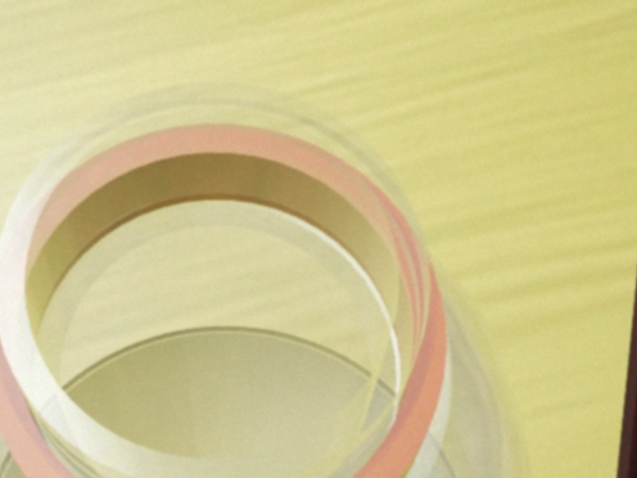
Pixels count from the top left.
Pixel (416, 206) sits 334 mm from the camera.
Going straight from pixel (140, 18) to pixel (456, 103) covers 78 mm.
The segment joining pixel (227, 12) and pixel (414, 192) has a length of 64 mm.
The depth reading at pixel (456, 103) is 344 mm.
